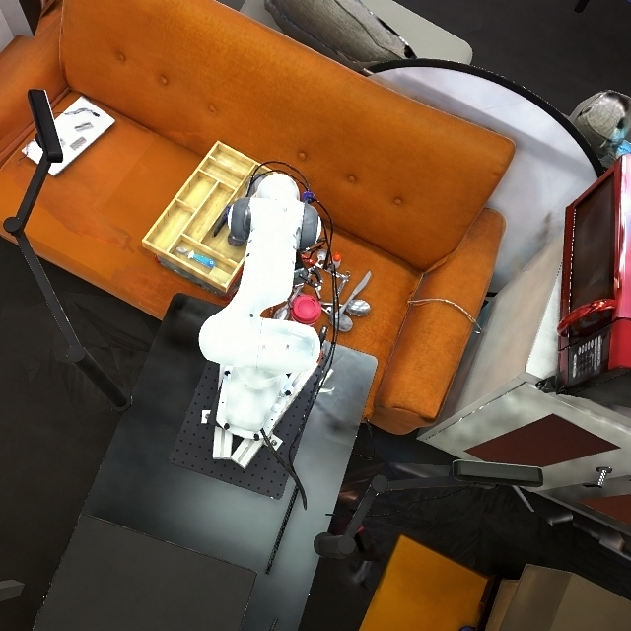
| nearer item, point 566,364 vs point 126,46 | point 566,364 |
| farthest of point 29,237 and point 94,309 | point 94,309 |
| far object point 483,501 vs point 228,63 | point 483,501 |
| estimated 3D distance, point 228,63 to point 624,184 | 4.2 ft |
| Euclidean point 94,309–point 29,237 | 1.4 ft |
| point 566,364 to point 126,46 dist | 5.6 ft |
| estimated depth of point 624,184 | 4.5 ft |
